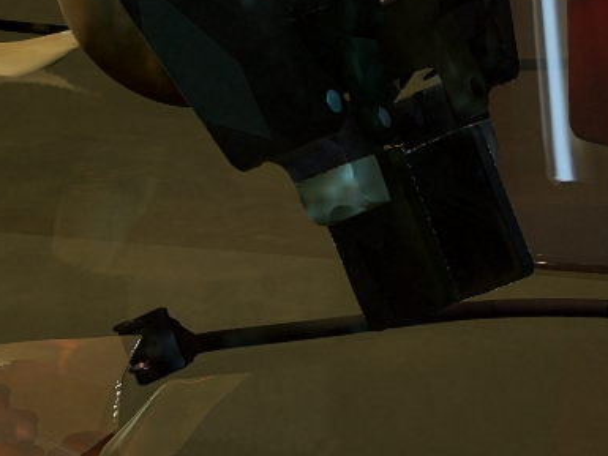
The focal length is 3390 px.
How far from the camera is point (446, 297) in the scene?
29.64 inches

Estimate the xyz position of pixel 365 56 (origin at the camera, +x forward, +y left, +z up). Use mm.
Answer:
(752, -14, 38)

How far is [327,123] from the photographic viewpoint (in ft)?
2.40

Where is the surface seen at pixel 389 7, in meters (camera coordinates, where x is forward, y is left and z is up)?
(0.785, -0.020, 0.051)

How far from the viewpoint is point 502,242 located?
78.4 cm

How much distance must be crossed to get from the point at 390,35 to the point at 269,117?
6.4 cm

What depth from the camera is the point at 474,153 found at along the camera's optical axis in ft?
2.57

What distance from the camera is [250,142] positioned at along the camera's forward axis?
0.74 m

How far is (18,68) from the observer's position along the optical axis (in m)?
1.43

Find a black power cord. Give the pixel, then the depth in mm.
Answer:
(161, 340), 938 mm

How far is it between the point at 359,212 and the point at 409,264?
0.053ft

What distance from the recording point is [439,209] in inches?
31.15

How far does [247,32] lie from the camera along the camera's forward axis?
0.72 meters
